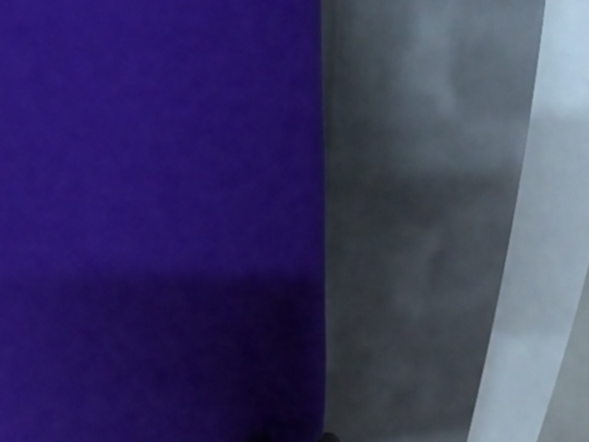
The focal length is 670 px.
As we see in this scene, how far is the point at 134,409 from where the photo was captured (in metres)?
0.106

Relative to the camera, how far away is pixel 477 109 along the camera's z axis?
0.121 m

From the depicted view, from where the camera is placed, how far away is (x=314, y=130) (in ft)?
0.282

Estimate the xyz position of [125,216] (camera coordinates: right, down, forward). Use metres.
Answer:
(-0.024, -0.001, 0.092)

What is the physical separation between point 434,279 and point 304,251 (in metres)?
0.054

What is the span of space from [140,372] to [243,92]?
48 mm

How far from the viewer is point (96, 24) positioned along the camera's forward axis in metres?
0.080

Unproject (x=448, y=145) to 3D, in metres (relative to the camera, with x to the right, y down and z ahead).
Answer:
(0.029, -0.015, 0.124)

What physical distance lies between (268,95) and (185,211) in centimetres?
2.0

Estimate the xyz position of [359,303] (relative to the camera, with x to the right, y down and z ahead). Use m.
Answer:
(0.014, 0.017, 0.139)

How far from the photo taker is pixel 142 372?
0.102m

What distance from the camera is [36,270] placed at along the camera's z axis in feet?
0.318

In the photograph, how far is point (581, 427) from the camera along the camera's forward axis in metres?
1.289

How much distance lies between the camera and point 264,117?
8.5 centimetres

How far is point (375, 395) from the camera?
15.2 centimetres

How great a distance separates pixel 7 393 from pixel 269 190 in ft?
0.201
